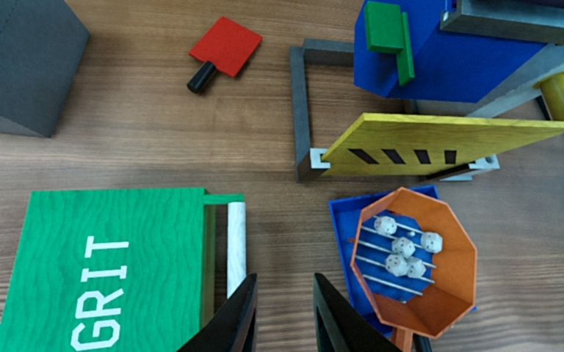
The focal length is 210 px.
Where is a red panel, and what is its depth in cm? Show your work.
Pixel: (238, 47)
Opposite edges: (197, 42), (238, 72)
Apparent size = sqrt((238 - 197)**2 + (72 - 42)**2) = 51 px
Actual size ~ 7.2 cm
Depth = focal length * actual size / apparent size = 210 * 7.2 / 51 = 29.6 cm
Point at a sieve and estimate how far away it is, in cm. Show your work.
Pixel: (441, 291)
Opposite edges: (365, 291), (468, 236)
Apparent size = sqrt((468 - 365)**2 + (291 - 236)**2) = 117 px
Actual size ~ 13.3 cm
Depth = focal length * actual size / apparent size = 210 * 13.3 / 117 = 23.9 cm
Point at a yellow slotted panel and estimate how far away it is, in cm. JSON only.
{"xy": [429, 144], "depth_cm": 18.1}
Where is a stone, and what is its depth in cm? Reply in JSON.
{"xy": [418, 267], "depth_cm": 23.2}
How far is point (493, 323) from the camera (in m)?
0.273
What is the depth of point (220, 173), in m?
0.268
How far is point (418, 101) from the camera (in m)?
0.320
